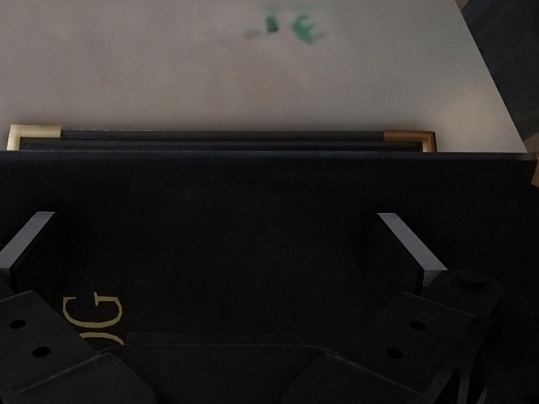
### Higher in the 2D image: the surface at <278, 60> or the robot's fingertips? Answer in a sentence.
In the 2D image, the surface at <278, 60> appears higher than the robot's fingertips.

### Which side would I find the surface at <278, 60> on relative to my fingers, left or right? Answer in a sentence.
To line up with the surface at <278, 60>, the gripper must shift right.

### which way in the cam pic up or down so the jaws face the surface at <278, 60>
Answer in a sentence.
For the fingers to point right at the surface at <278, 60>, the wrist-cam view says move up.

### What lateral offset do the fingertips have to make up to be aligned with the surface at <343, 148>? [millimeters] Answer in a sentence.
The side offset from the fingertips to the surface at <343, 148> works out to 65 mm right.

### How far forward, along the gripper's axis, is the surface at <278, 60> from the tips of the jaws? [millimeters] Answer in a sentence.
Counting only the direction the gripper points, the surface at <278, 60> is ahead of the jaw tips by 146 mm.

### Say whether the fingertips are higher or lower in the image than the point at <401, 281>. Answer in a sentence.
The fingertips are higher in the image.

